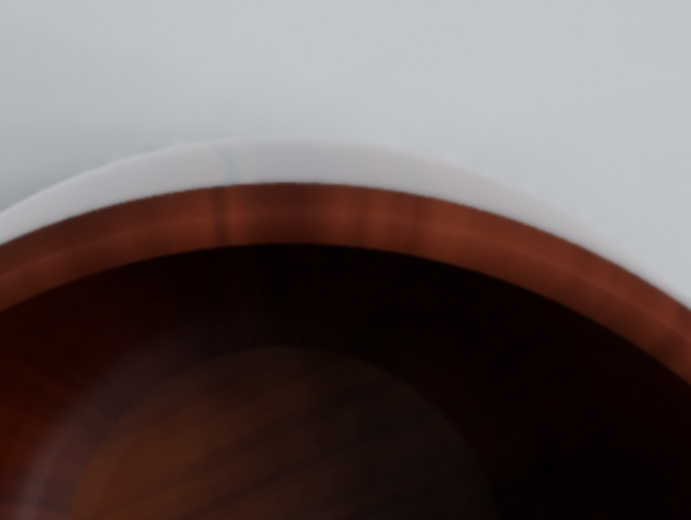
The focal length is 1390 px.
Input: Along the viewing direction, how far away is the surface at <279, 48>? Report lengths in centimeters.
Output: 14.4 centimeters.
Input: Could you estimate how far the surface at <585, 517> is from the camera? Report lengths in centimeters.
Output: 12.9 centimeters.
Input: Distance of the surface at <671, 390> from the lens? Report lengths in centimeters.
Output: 9.7 centimeters.
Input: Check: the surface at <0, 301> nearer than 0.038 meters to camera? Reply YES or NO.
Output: NO.
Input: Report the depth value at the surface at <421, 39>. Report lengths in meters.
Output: 0.145 meters.
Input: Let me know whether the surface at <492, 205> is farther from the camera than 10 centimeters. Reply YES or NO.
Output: NO.
